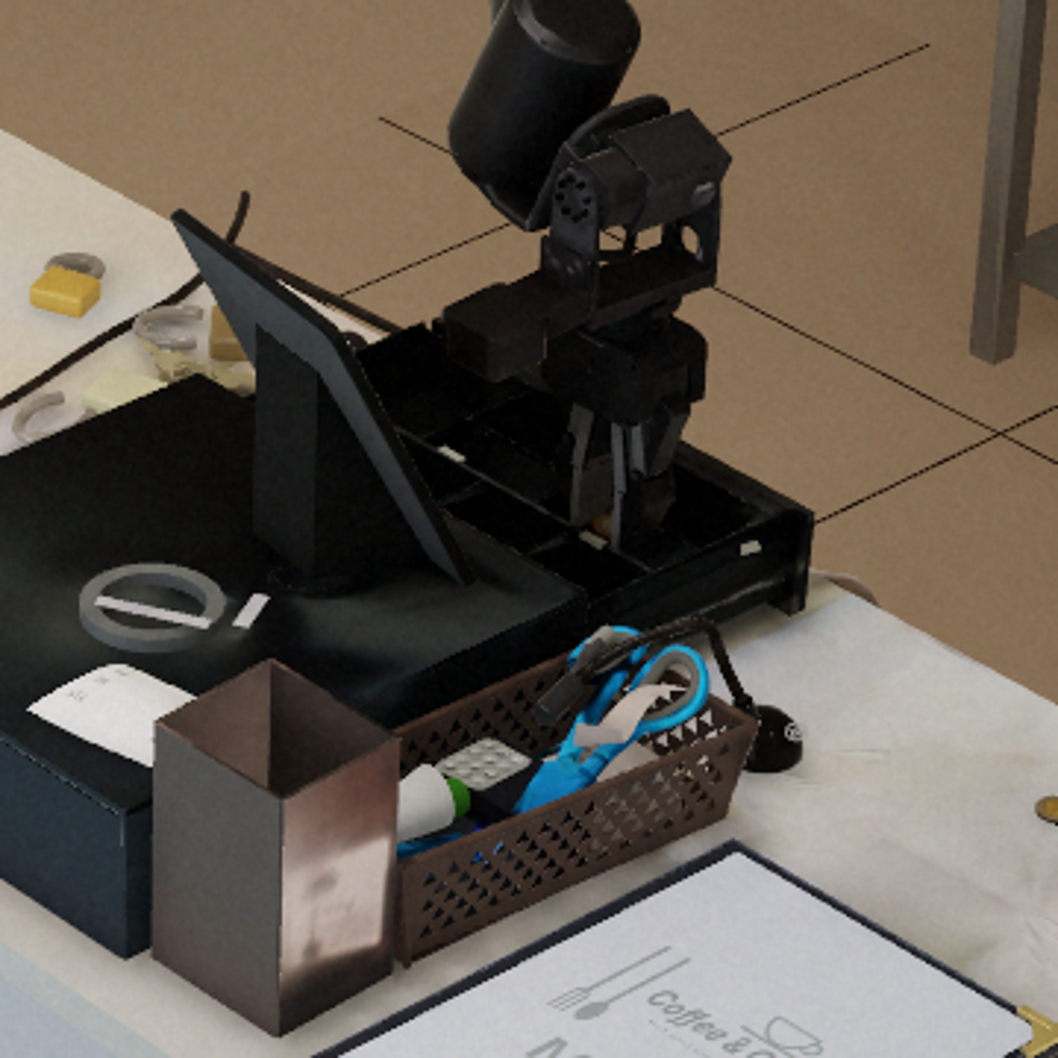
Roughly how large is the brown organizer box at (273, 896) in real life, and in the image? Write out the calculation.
Real size ≈ 19.8 cm
Edges: (272, 1036), (277, 661)
Size in pixels = √((277 - 272)² + (1036 - 661)²) = 375 px
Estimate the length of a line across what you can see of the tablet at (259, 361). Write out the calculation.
Real size ≈ 23.2 cm
Edges: (176, 209), (374, 570)
Size in pixels = √((374 - 176)² + (570 - 209)²) = 412 px
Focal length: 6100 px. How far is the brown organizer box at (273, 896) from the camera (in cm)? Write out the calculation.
Depth = focal length × real size / size in pixels = 6100 × 19.8 / 375 = 322.1 cm
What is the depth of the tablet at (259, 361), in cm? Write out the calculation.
Depth = focal length × real size / size in pixels = 6100 × 23.2 / 412 = 343.5 cm
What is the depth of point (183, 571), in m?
3.378
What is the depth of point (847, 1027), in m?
3.170
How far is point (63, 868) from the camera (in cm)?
325.2
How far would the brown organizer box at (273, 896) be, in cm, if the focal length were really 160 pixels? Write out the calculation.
Depth = focal length × real size / size in pixels = 160 × 19.8 / 375 = 8.4 cm
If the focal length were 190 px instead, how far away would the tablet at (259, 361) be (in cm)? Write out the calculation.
Depth = focal length × real size / size in pixels = 190 × 23.2 / 412 = 10.7 cm
